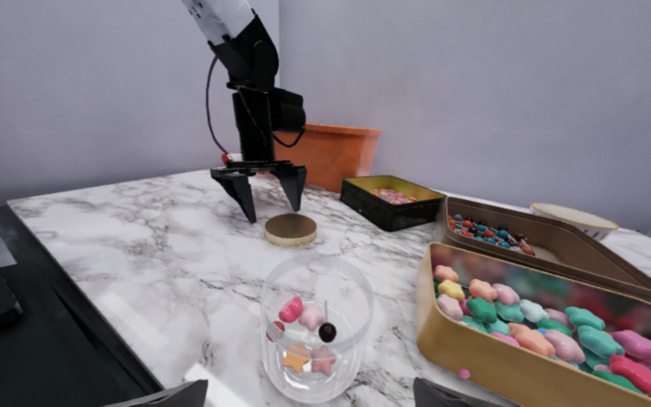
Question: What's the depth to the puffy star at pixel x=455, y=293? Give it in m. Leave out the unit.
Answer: 0.189

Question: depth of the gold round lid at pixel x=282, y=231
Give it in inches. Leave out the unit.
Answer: 11.5

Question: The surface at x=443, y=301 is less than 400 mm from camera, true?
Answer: yes

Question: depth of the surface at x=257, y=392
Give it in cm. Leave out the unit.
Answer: 13.0

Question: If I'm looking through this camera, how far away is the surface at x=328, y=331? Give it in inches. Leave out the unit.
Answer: 6.1

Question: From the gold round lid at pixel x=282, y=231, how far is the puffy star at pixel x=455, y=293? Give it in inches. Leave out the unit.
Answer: 8.8

